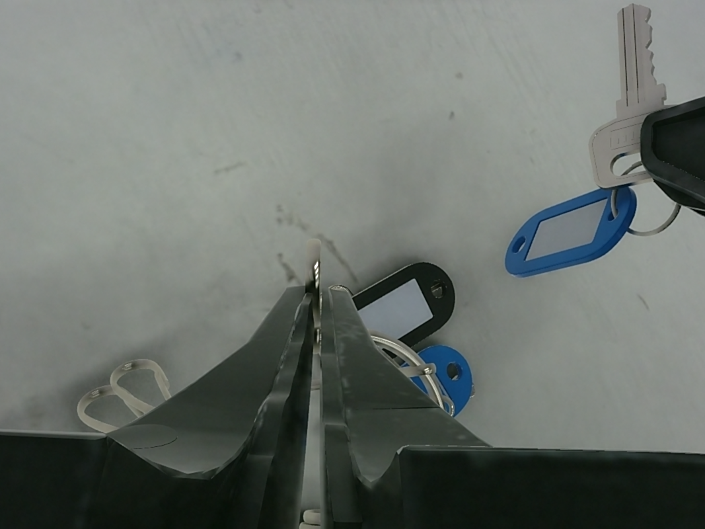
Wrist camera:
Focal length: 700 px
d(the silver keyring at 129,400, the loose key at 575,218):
12.4 centimeters.
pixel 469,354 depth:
23.0 centimeters.
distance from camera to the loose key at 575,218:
19.0 centimeters.
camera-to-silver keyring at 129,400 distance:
16.6 centimeters.
